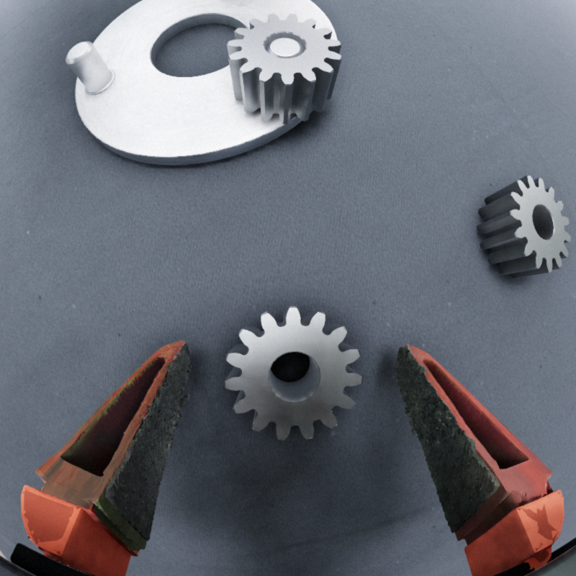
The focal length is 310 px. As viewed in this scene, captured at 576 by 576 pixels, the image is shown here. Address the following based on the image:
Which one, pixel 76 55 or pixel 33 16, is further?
pixel 33 16

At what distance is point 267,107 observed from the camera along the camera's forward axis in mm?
103

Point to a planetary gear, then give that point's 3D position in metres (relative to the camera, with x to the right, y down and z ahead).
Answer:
(286, 337), at (0.000, 0.014, 0.092)

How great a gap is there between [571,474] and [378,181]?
223 millimetres

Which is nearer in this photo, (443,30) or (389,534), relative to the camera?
(389,534)

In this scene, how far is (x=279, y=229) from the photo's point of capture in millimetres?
119

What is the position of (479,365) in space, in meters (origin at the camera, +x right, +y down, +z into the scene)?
(0.086, 0.035, 0.120)

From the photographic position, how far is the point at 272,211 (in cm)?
12.0

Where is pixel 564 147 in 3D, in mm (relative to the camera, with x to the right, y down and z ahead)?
(181, -87, 133)

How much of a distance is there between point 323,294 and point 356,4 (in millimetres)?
175

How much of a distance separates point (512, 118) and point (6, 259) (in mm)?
286

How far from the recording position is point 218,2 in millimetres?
118

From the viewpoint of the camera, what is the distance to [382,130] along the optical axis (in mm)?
125

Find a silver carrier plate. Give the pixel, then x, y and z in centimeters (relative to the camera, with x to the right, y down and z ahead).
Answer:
(142, 111), at (-6.4, -7.7, 11.2)

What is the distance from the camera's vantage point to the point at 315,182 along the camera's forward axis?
121mm

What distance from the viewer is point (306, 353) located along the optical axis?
0.092 metres

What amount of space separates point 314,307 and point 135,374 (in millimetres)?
68

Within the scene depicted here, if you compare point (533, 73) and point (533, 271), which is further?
point (533, 73)

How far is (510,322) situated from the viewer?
12.2 cm
